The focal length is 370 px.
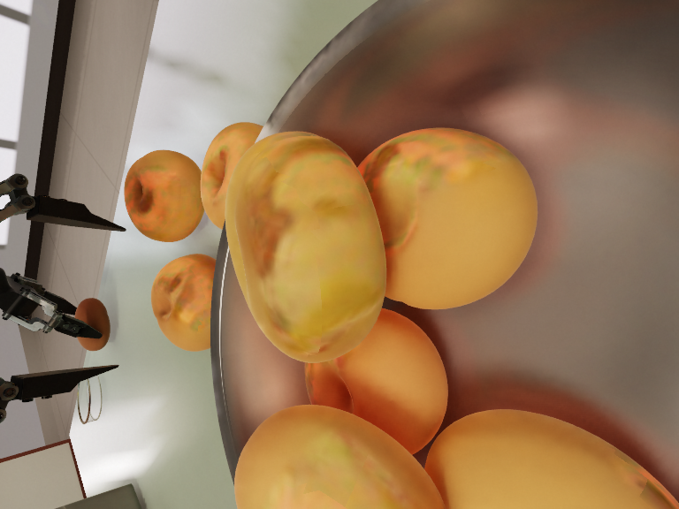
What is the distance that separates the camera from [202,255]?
1.111 ft

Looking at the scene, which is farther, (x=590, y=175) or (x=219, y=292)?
(x=219, y=292)

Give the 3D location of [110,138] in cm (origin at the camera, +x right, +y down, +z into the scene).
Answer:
(-109.2, -55.3, 177.9)

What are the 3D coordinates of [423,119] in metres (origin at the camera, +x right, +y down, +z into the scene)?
(0.041, -0.066, 0.183)

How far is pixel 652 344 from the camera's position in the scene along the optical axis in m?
0.145

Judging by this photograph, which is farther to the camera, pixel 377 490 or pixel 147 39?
pixel 147 39

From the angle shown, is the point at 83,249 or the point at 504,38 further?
the point at 83,249

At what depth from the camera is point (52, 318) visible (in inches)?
18.23

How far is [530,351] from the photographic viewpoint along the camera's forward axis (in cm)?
17.4

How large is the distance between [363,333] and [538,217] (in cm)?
9.9

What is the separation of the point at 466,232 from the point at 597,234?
6.3 centimetres

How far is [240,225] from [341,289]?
0.148ft

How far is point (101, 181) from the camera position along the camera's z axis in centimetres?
185.9

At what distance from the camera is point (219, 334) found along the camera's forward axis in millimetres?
204

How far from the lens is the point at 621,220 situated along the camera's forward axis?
0.152 m

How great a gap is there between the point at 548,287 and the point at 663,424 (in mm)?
63

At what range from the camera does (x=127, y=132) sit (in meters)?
1.625
